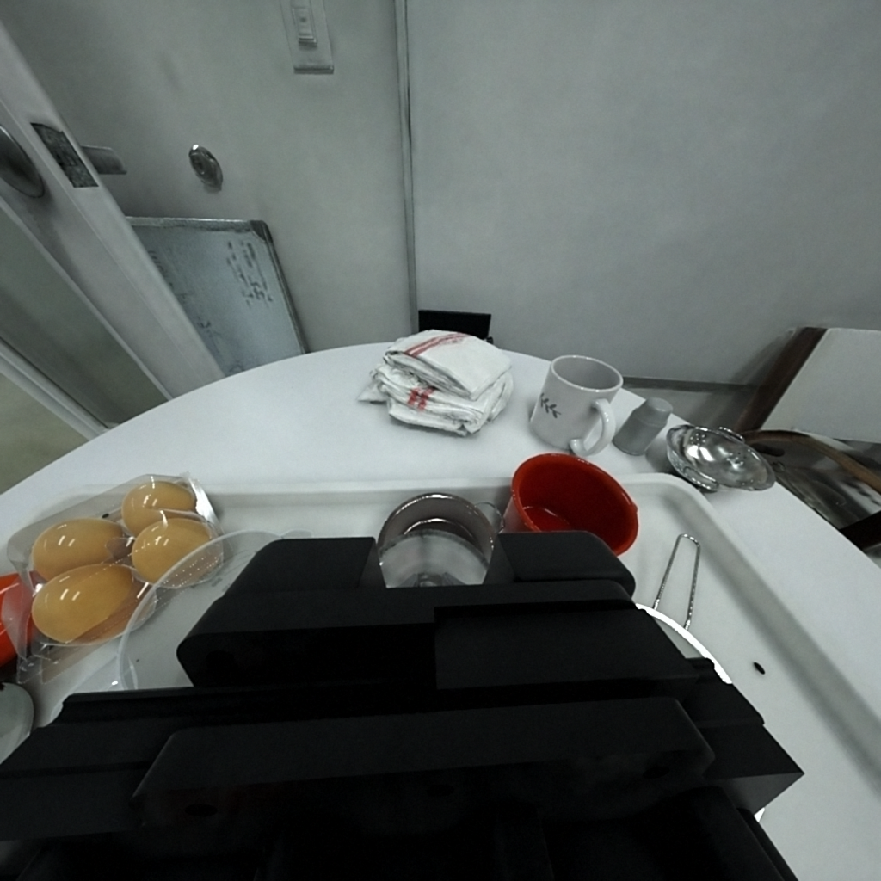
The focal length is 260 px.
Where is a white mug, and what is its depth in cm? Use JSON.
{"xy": [584, 403], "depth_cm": 29.3}
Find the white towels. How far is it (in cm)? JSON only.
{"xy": [388, 385], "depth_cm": 35.7}
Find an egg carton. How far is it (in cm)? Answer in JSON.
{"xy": [67, 619], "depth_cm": 15.4}
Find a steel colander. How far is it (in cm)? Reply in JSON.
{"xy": [712, 480], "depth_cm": 27.4}
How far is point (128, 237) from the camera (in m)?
0.405
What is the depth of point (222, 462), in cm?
31.9
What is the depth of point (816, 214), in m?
0.522
